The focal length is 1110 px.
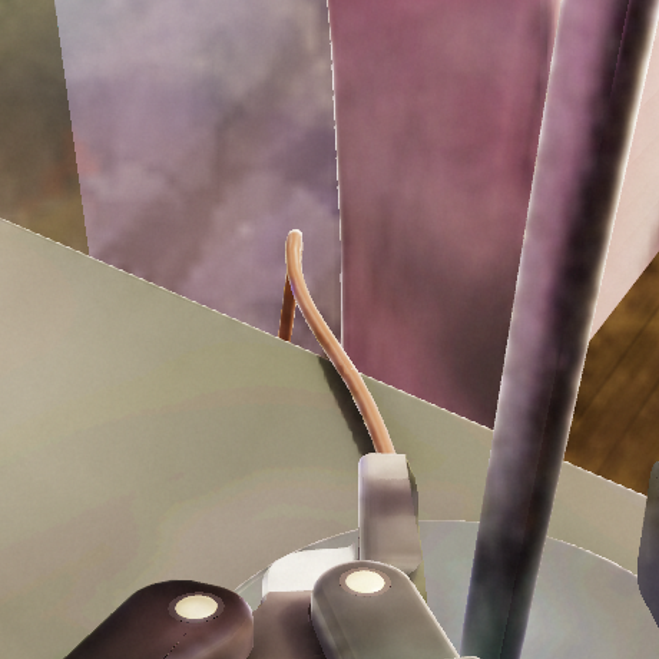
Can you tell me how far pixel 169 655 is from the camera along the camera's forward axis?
108 mm

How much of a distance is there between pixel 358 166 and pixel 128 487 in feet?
0.676

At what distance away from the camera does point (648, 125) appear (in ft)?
1.801

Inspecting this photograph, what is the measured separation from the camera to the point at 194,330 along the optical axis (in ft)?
1.118

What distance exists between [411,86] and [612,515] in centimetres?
19.8

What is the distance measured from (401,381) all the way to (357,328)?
0.031 m

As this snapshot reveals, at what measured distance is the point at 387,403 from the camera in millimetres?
315

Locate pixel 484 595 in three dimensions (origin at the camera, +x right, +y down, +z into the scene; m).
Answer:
(0.023, 0.039, 0.161)

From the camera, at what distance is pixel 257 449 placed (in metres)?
0.298

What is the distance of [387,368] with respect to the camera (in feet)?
1.636

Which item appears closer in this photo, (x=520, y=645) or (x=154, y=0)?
(x=520, y=645)

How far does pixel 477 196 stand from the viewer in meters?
0.425

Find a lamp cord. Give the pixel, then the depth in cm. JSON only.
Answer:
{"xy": [378, 429], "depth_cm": 29.7}

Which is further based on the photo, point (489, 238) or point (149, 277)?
point (149, 277)

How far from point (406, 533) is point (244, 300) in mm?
805

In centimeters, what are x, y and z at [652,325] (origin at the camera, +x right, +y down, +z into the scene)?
(43.1, -0.5, 147.2)

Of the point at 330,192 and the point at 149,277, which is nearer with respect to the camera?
the point at 149,277

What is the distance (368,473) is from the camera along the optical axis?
156 millimetres
